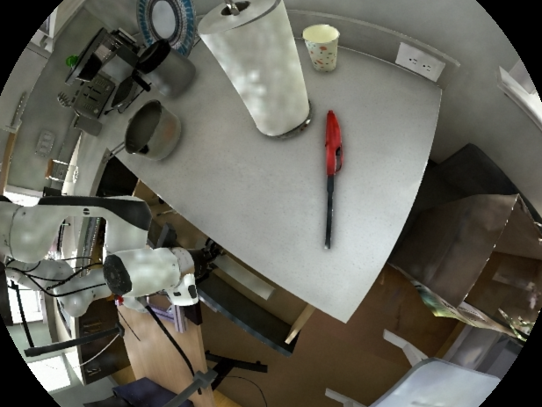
Measured from the camera, the kitchen paper roll seen at 255,40 is 19 cm away.
Measured from the camera, the metal pot seen at 159,126 is 44 cm away.
Measured from the camera, the point at 389,293 is 107 cm away.
